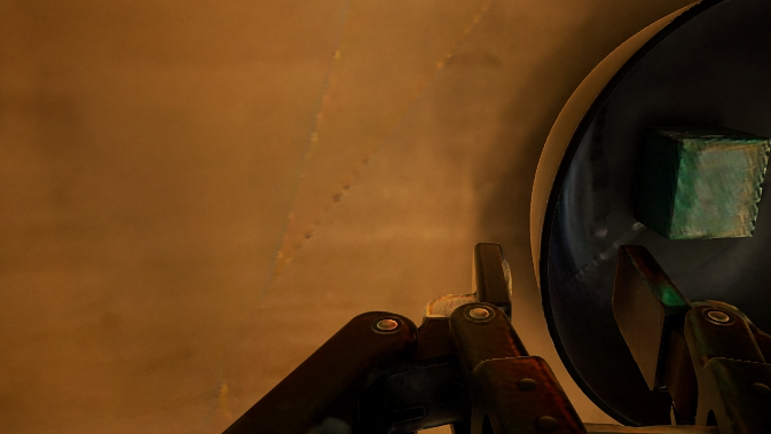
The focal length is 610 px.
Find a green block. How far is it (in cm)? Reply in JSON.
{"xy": [678, 162], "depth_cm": 22.6}
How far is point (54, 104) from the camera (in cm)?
20.6
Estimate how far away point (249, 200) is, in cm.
23.0
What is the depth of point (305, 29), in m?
0.22
